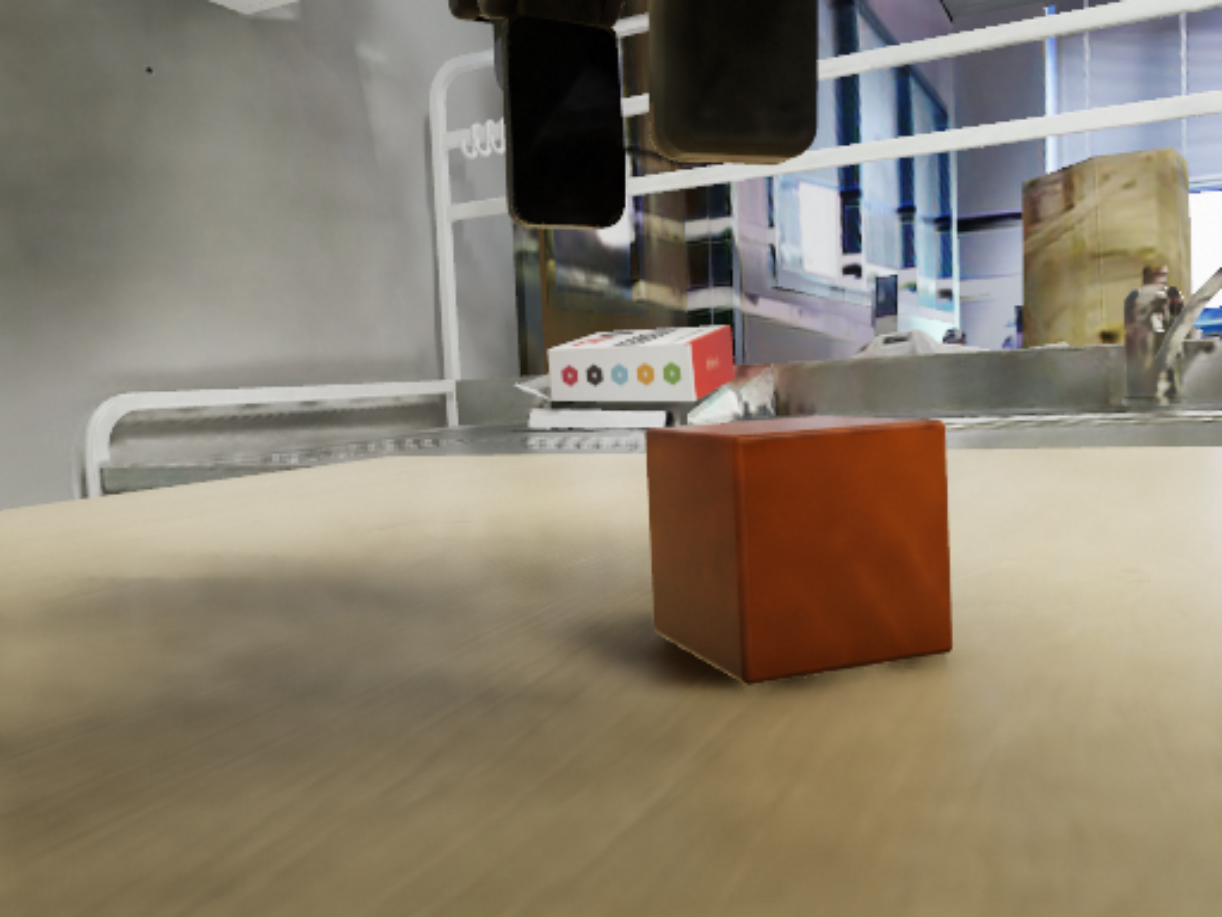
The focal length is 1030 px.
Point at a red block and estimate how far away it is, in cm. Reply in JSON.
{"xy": [800, 564], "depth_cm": 16.2}
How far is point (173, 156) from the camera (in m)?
1.049
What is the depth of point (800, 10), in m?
0.134
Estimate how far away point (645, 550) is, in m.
0.294
